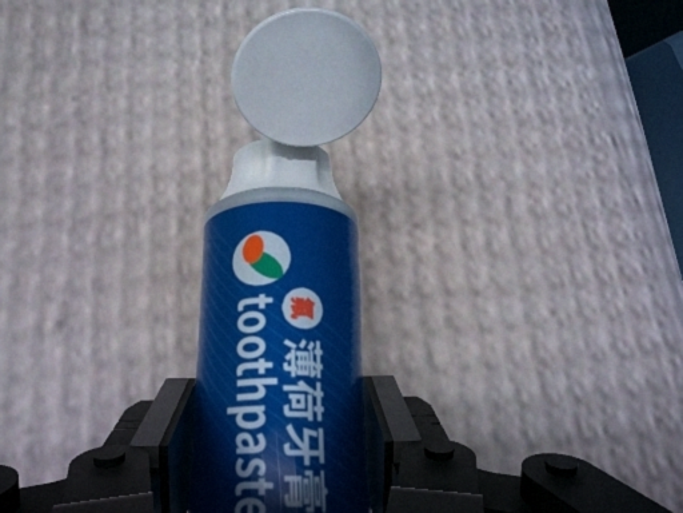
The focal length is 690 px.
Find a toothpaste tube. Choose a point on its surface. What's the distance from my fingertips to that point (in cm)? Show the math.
Where the fingertips would meet: at (281, 428), depth ≈ 15.0 cm
Toothpaste tube: at (243, 450), depth ≈ 13.0 cm
Ahead = object depth - fingertip depth = 13.0 - 15.0 = -2.0 cm
Right of the fingertips ≈ -0.5 cm
Down from the fingertips ≈ -0.1 cm
Total distance = sqrt(ahead^2 + right^2 + down^2) = sqrt((-2.0)^2 + (-0.5)^2 + (-0.1)^2) = 2.1 cm
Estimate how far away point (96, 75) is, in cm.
22.4
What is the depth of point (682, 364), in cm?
20.1
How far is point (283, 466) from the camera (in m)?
0.128
